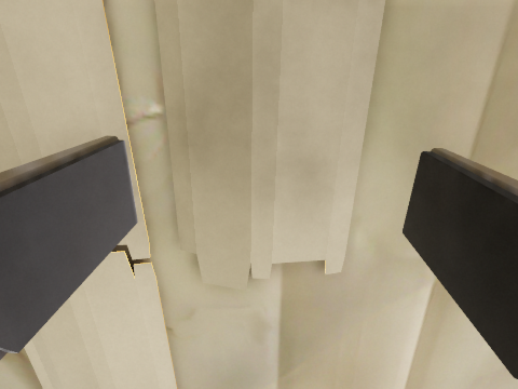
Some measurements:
In the image seen by the wrist camera, must the arm shift upward or downward to aim at the spot at pixel (273, 47)? Reply in plain English.
=> Nudge it up.
Give the straight-line distance between the cardboard blank near (233, 162) and the tool tip. Reply in plain English.
=> That's about 33 mm.
In tool terms, how much left/right and up/down until the tool tip points at the spot at pixel (72, 32)? Reply in plain English.
=> It needs 74 mm to the left and 47 mm up.
